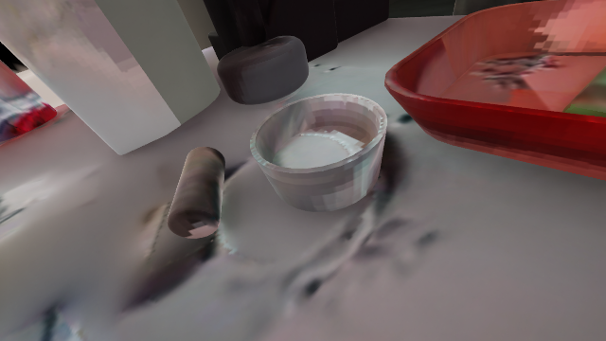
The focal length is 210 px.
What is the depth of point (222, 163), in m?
0.097
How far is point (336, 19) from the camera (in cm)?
20.9
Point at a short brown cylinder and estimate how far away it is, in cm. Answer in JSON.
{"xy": [191, 207], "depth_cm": 7.0}
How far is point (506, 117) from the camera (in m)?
0.059
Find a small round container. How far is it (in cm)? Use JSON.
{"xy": [312, 175], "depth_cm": 6.2}
